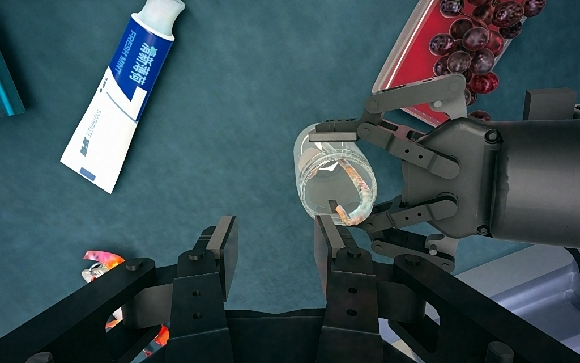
The surface at (353,260) lies at a distance from the curved whitish strip at pixel (366,194) of about 13.1 cm.
In camera coordinates, the surface at (137,139) has a depth of 33.1 cm.
Along the camera's viewing axis, the curved whitish strip at pixel (366,194) is 23.7 cm out.
